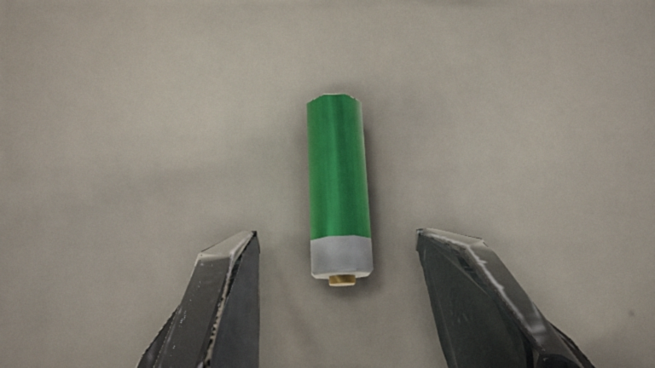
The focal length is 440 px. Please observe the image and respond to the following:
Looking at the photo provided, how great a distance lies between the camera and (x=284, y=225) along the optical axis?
0.373 ft

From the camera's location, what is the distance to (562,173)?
0.119 meters

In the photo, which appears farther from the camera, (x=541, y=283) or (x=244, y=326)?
(x=541, y=283)

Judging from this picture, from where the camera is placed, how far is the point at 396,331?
4.18 inches

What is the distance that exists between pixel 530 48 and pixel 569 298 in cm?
7.2

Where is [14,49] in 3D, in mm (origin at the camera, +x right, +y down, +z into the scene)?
(-90, -39, 128)

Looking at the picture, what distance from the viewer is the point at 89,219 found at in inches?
4.46

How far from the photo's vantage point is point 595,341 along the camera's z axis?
0.349 feet

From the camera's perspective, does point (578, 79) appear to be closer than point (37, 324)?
No

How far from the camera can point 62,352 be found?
104 millimetres

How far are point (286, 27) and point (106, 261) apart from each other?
3.20 inches

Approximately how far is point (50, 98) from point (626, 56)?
0.166m

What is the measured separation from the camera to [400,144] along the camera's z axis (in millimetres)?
121

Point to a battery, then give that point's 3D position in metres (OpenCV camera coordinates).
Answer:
(349, 227), at (0.005, 0.010, 0.099)

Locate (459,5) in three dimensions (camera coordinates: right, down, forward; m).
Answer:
(0.040, -0.055, 0.136)

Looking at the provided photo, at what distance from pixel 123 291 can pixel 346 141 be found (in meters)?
0.065

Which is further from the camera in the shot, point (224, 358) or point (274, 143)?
point (274, 143)

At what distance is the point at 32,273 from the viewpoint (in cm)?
10.9
